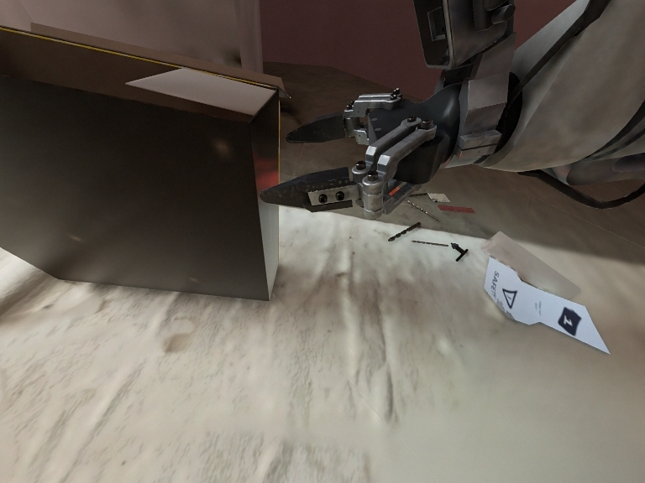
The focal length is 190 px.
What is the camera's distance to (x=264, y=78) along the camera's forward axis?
0.715 feet

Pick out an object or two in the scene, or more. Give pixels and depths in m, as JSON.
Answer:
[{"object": "white paper leaflet", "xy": [527, 306], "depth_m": 0.354}, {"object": "greyish beige sheet", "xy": [507, 251], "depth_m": 0.453}]

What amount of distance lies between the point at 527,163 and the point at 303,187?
146 mm

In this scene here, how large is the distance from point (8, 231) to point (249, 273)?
0.22m

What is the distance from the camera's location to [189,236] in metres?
0.17

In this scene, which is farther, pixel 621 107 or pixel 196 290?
pixel 196 290

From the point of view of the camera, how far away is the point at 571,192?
14.3cm

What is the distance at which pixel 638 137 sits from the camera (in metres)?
0.10

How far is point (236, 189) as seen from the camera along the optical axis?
13.4 cm

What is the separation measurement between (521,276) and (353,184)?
0.52m

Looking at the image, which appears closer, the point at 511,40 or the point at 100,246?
the point at 511,40

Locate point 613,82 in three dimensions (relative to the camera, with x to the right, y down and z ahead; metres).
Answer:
(0.134, -0.073, 0.086)

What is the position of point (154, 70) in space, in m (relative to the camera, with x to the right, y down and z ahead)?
(-0.137, -0.139, 0.152)

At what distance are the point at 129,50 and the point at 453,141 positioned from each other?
0.34 meters

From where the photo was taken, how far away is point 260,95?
5.34 inches

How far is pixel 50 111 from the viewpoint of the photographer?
0.333 ft

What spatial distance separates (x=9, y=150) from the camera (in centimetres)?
11.9
